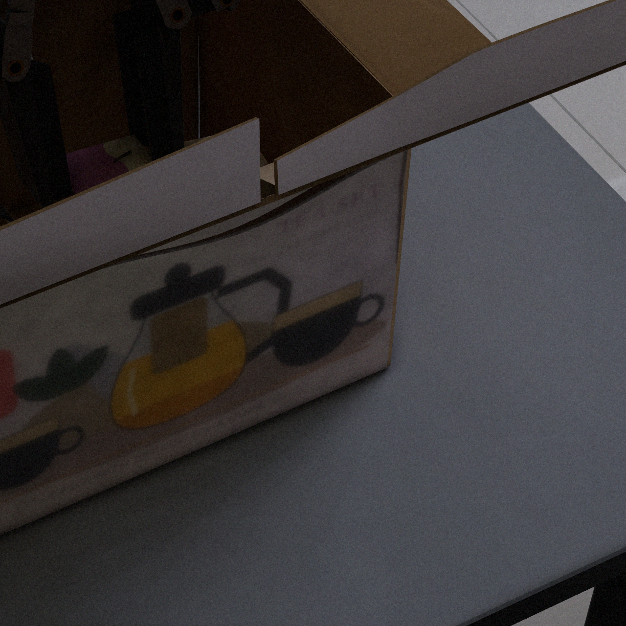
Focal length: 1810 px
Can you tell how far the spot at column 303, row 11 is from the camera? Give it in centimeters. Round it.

66

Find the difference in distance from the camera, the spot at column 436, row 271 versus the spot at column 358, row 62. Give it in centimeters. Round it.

11

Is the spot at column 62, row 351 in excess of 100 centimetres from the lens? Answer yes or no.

no

